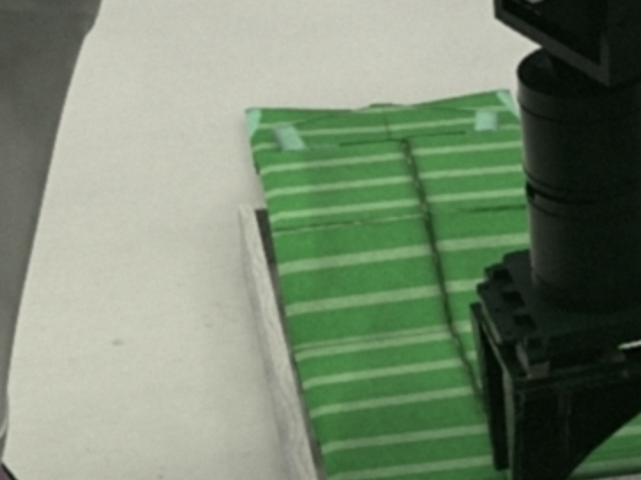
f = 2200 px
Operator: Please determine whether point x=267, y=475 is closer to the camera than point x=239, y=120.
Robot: yes
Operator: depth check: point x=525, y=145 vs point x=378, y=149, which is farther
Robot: point x=378, y=149
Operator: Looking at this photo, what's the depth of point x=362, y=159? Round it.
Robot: 1.24 m
